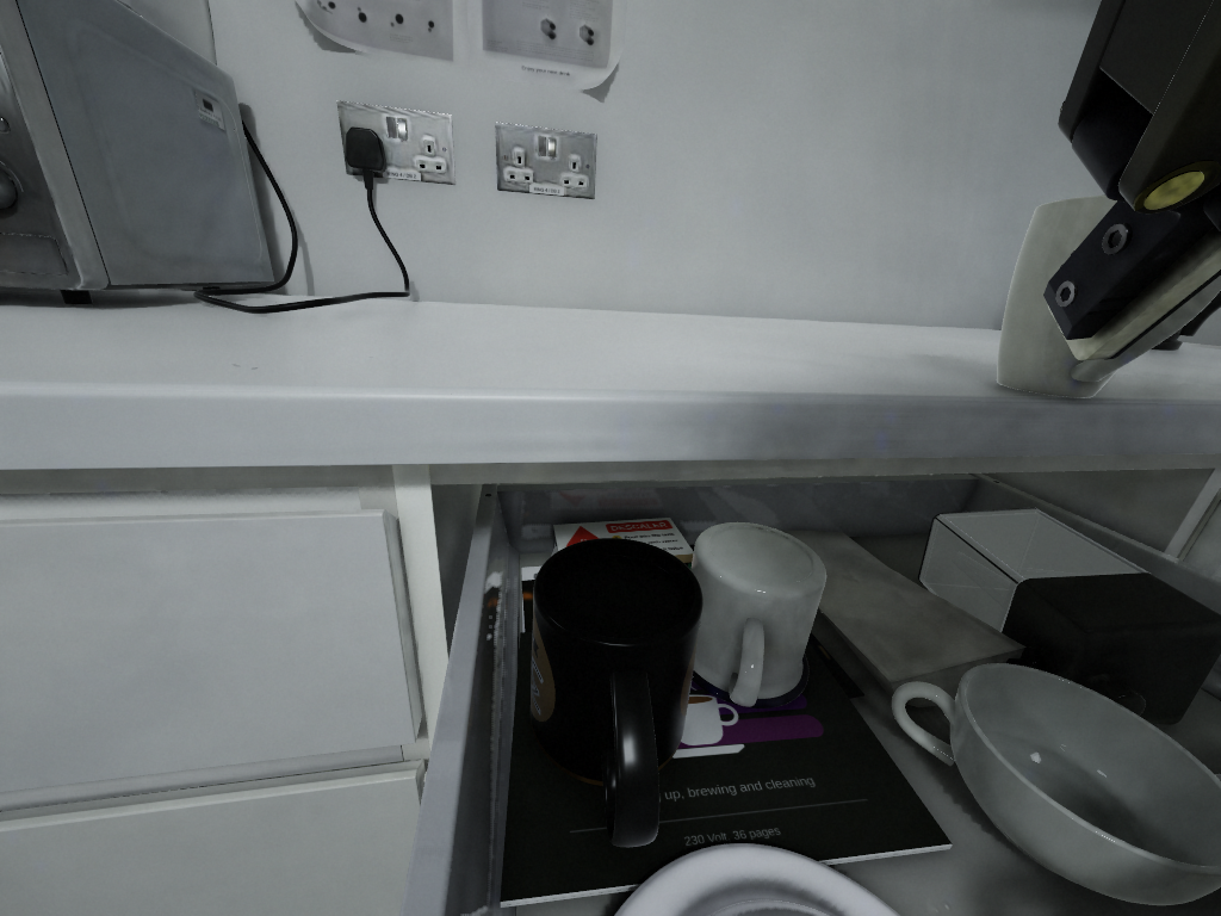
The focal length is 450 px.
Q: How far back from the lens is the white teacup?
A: 0.216m
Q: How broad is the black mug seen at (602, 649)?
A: 0.081m
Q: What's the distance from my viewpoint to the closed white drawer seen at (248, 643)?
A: 0.229m
